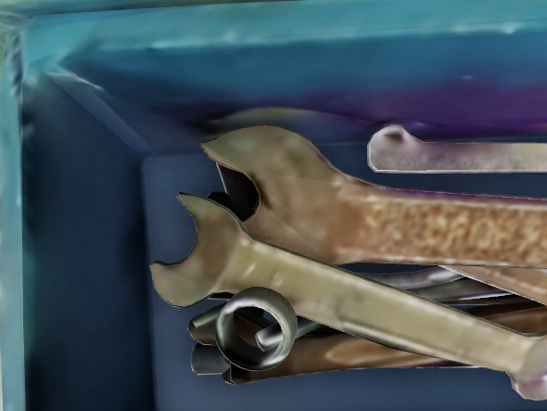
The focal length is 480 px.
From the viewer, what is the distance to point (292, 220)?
0.441 ft

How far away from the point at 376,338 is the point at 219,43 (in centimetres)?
8.5

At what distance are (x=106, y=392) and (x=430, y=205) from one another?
102mm

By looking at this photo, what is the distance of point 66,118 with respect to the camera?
0.387 ft

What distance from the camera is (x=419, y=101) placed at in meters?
0.13

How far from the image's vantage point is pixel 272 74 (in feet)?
0.37

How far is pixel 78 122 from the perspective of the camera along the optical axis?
0.403ft

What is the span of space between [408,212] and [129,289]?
0.09 m

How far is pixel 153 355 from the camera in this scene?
157mm

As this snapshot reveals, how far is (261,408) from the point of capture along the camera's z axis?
15.4cm

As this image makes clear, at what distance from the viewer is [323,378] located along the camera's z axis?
152 millimetres

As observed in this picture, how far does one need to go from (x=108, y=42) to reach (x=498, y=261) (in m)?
0.11

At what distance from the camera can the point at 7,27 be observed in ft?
0.37

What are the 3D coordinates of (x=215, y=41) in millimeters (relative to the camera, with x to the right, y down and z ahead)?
(-12, -34, 101)

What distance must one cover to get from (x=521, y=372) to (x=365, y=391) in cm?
4.9

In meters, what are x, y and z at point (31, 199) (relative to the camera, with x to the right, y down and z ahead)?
(-0.051, -0.001, 0.105)

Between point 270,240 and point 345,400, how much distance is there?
2.41 inches

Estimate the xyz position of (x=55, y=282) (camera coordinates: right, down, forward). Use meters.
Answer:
(-0.049, 0.018, 0.112)
